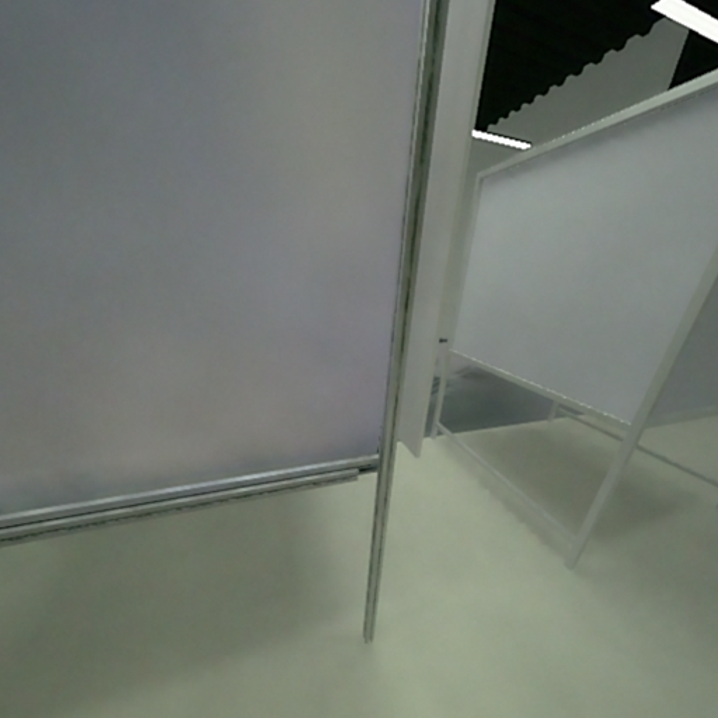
The 3D distance between the surface at (20, 139) and the surface at (241, 243) comes to 25.3 centimetres.
Looking through the camera, the surface at (153, 49) is about 39.9 centimetres away.
The surface at (212, 215) lies at a distance from the surface at (132, 261) of about 13.4 centimetres.
The surface at (227, 66) is at a depth of 42.6 centimetres.
The image puts the surface at (132, 261) at a depth of 43.4 centimetres.
